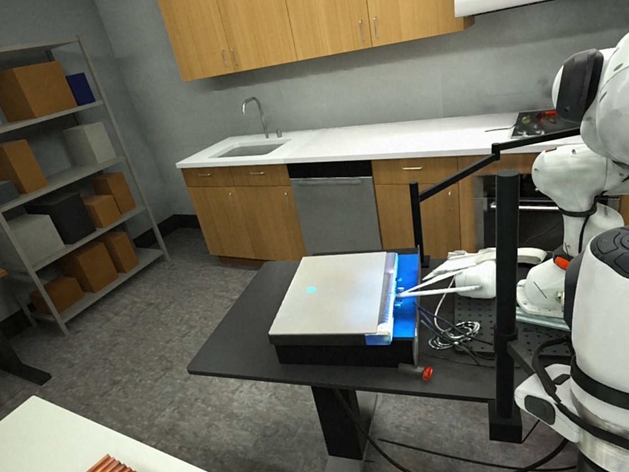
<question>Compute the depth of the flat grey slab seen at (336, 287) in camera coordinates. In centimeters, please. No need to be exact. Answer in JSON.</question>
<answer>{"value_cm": 117}</answer>
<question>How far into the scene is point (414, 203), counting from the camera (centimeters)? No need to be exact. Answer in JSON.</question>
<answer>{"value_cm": 134}</answer>
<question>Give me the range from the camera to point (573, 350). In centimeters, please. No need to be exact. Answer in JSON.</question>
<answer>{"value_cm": 47}</answer>
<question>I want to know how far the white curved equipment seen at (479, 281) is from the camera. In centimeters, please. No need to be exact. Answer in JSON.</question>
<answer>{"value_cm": 113}</answer>
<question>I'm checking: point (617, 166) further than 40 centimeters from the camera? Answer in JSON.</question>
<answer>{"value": true}</answer>
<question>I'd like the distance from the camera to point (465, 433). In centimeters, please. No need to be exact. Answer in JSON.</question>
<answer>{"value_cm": 168}</answer>
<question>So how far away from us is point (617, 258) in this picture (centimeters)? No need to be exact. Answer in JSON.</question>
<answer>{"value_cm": 30}</answer>
